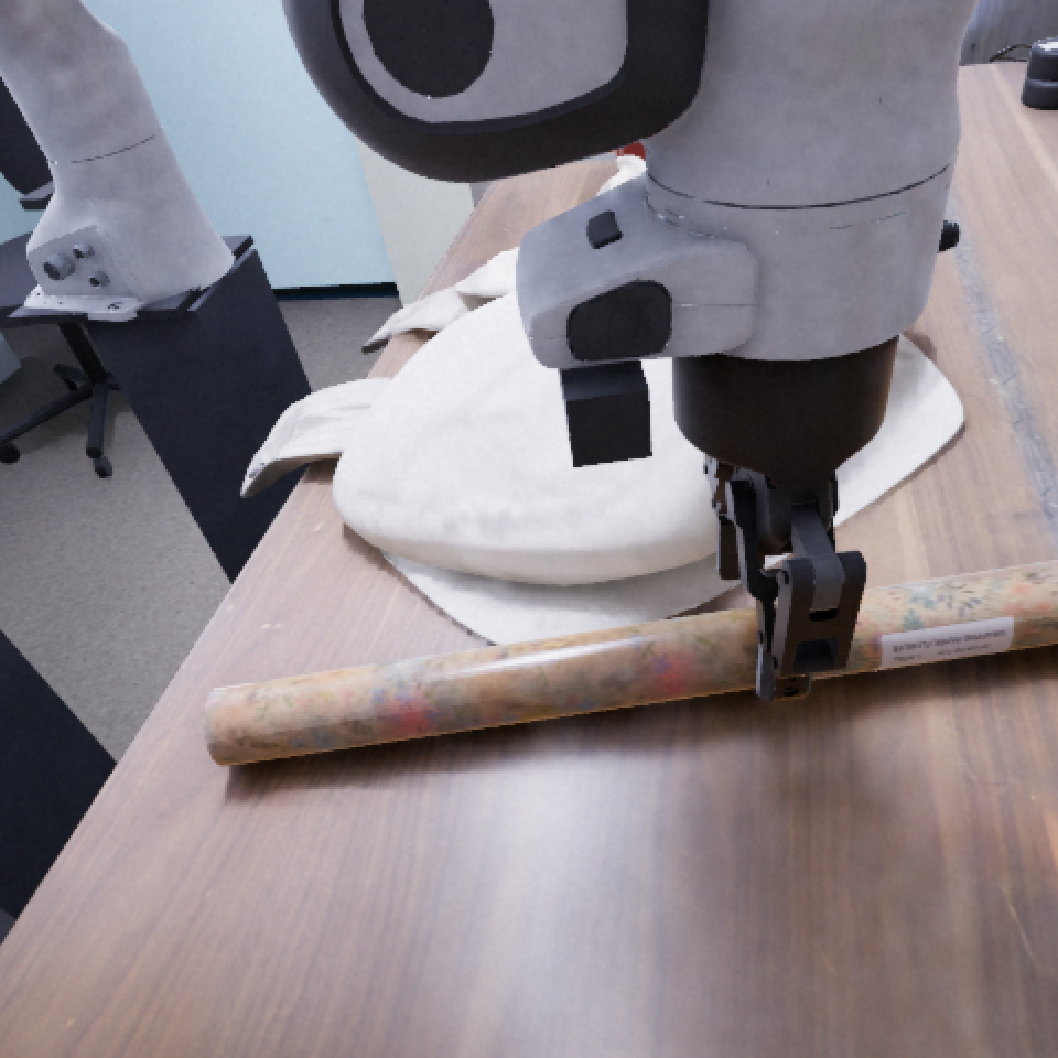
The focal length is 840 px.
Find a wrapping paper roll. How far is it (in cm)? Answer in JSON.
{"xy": [274, 726], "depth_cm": 39.2}
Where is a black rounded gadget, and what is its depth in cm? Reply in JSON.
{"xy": [1050, 60], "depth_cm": 85.4}
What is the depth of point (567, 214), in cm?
28.3
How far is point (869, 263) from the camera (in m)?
0.23
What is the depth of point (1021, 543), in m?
0.45
